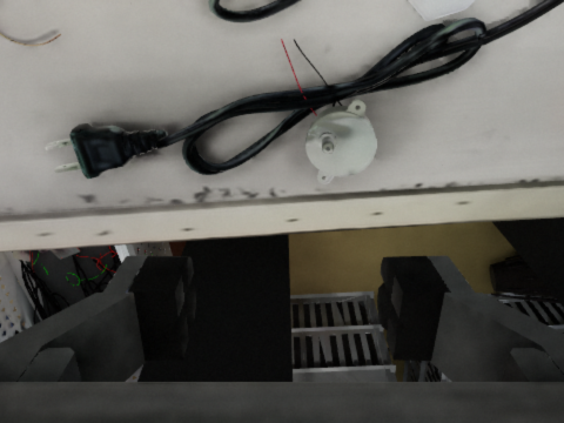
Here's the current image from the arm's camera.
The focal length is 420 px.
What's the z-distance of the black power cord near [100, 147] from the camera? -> Roughly 21.9 cm from the viewpoint.
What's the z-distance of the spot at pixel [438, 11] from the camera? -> Roughly 20.0 cm from the viewpoint.
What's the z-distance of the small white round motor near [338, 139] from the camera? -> Roughly 20.5 cm from the viewpoint.
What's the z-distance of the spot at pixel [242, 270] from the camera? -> Roughly 52.7 cm from the viewpoint.
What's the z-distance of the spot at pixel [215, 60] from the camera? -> Roughly 21.3 cm from the viewpoint.
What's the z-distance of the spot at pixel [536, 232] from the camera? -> Roughly 80.8 cm from the viewpoint.
